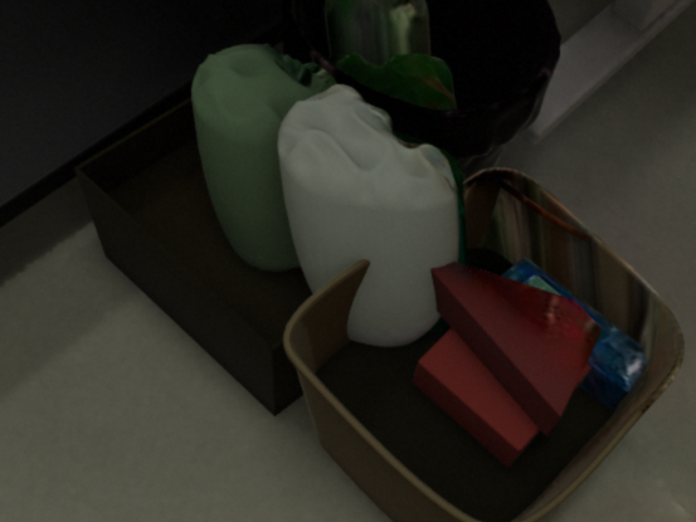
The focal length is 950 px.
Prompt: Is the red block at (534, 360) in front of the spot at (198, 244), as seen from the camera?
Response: yes

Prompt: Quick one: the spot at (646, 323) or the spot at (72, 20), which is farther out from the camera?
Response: the spot at (72, 20)

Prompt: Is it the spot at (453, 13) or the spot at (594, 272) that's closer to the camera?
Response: the spot at (594, 272)

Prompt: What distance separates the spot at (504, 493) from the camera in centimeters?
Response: about 80.5 centimetres

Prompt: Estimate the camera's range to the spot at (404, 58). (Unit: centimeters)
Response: about 93.3 centimetres

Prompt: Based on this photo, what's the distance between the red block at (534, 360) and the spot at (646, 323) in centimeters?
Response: about 12.2 centimetres

